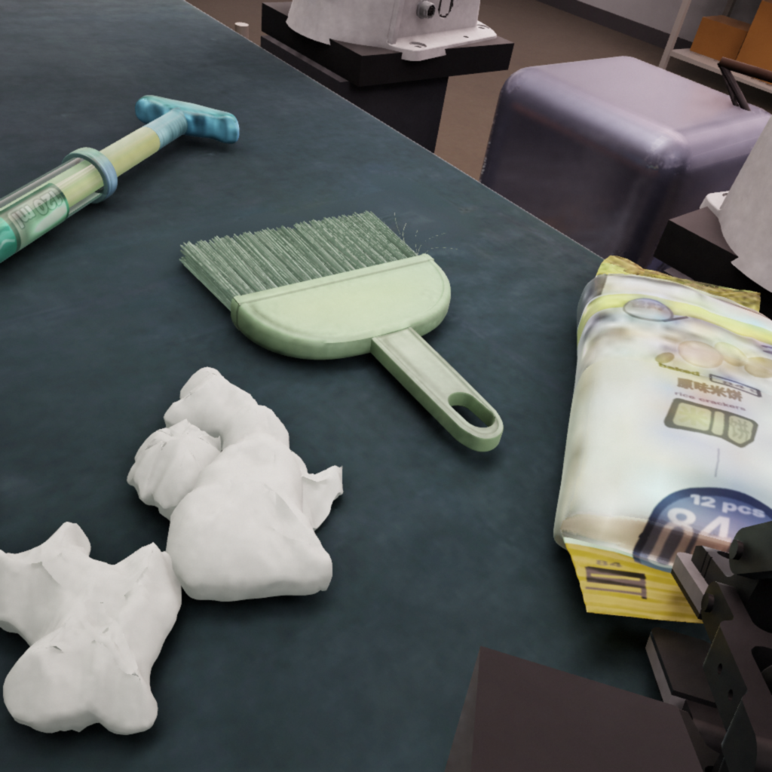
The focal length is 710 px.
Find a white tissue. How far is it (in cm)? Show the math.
Location: (257, 471)
Edges: (174, 509), (299, 467)
Apparent size = sqrt((299 - 174)**2 + (509 - 467)**2) = 132 px
True size ~ 4.5 cm
Depth = focal length * true size / apparent size = 710 * 4.5 / 132 = 24.2 cm
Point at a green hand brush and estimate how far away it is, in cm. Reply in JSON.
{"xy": [320, 281], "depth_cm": 36.2}
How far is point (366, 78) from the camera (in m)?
0.654
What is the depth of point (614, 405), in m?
0.287
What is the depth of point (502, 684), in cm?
8.4
